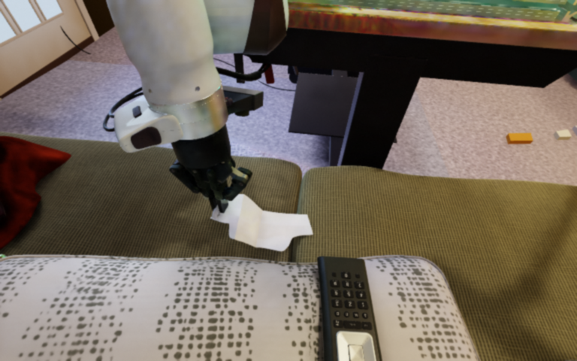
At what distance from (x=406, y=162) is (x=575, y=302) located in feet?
2.740

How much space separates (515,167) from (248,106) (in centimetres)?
135.8

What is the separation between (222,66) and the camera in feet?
5.804

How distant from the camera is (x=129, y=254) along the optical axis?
479 mm

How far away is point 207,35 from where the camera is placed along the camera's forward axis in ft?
0.900

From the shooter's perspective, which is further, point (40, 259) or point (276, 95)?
point (276, 95)

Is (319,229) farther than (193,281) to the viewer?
Yes

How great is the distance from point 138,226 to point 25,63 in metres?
1.686

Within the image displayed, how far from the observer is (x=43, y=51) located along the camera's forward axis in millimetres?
1600

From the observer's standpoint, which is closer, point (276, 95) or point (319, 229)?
point (319, 229)

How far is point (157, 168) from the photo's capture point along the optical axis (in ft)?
1.932

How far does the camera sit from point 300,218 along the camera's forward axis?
0.519 meters

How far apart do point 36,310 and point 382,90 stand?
0.567 m

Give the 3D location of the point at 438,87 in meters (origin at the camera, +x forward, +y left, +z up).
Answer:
(1.682, -0.913, 0.565)

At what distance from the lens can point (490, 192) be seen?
1.880ft

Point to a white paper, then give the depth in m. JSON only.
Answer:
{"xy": [243, 210], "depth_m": 0.484}

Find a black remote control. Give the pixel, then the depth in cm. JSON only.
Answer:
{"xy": [354, 343], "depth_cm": 24.9}

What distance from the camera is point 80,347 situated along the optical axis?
24.4 cm

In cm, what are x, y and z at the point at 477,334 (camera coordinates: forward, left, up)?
(40.6, -27.8, -22.6)
